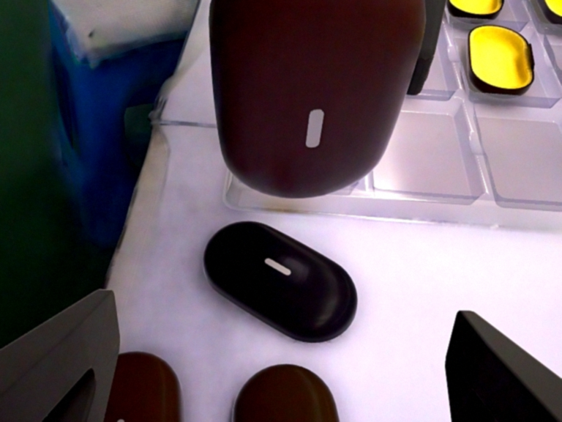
From the look of it, pixel x=303, y=113 is 13.4 centimetres from the camera.
The camera sees pixel x=28, y=266 at a depth of 127.9 centimetres.
Of pixel x=178, y=384 and pixel x=36, y=84, the more remote from the camera is pixel x=36, y=84.
The image puts pixel x=421, y=245 at a depth of 33.6 centimetres.
The depth of pixel x=129, y=22 is 107.4 centimetres.
